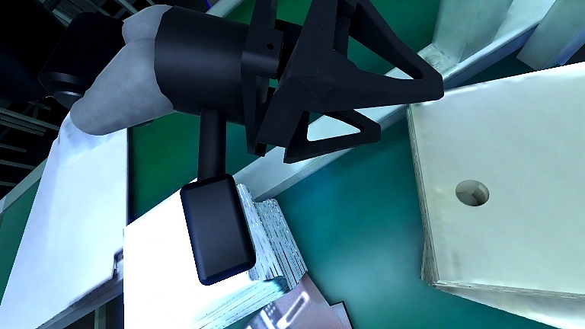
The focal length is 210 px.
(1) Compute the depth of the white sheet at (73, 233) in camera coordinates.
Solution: Around 0.484 metres.
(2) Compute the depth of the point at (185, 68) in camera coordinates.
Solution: Around 0.102 metres.
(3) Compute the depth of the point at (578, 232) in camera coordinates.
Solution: Around 0.137 metres.
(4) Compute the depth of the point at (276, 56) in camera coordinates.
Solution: Around 0.077 metres.
